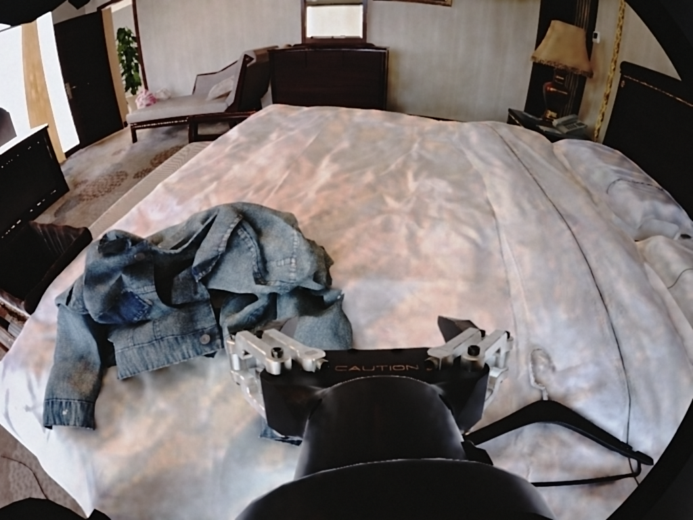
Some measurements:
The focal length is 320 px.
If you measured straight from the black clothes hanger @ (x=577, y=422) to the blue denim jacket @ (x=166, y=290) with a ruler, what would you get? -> Roughly 72.0 cm.
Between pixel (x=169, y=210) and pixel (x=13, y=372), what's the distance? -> I get 59.3 cm.
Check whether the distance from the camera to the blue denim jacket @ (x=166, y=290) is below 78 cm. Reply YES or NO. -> YES
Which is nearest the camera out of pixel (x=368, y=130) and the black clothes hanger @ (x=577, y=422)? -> The closer one is the black clothes hanger @ (x=577, y=422).
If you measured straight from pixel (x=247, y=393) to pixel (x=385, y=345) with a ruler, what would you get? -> Close to 37.1 cm.
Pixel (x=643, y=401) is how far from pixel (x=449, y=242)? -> approx 51.8 cm
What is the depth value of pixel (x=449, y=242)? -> Its depth is about 68.3 cm.
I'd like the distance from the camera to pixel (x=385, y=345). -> Roughly 48.9 cm.
